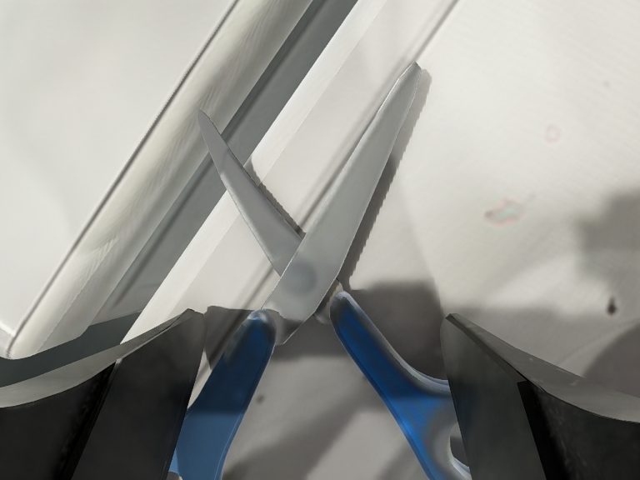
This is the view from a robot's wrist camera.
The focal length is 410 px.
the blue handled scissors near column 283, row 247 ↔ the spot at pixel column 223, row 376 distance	1.9 inches
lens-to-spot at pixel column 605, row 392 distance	3.0 inches
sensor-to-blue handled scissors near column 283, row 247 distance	5.9 inches
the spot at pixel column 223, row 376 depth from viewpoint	5.5 inches
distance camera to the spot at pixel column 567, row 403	2.8 inches
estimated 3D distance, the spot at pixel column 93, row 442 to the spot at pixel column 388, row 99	5.3 inches
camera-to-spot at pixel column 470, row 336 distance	4.5 inches
